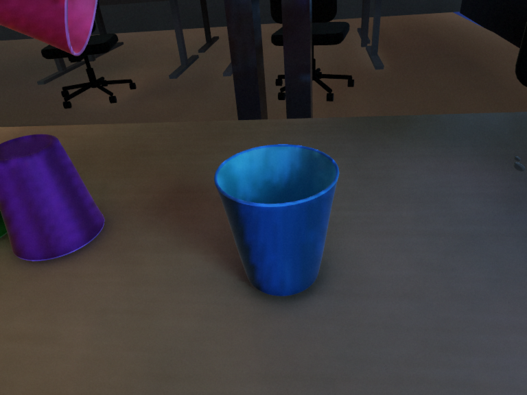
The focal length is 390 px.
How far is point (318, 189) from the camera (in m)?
0.264
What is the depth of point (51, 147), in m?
0.296
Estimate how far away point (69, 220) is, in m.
0.311
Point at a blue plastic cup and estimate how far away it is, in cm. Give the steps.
Pixel: (276, 199)
Opposite edges: (266, 145), (313, 283)
Size in the image = √((313 - 266)² + (283 - 145)²) = 146 px
Actual size ≈ 10.0 cm
Distance = focal length · actual size / size in the image = 390 · 10.0 / 146 = 26.7 cm
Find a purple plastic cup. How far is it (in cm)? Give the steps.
Pixel: (51, 190)
Opposite edges: (27, 135), (64, 255)
Size in the image = √((64 - 27)² + (255 - 135)²) = 126 px
Actual size ≈ 10.2 cm
Distance = focal length · actual size / size in the image = 390 · 10.2 / 126 = 31.6 cm
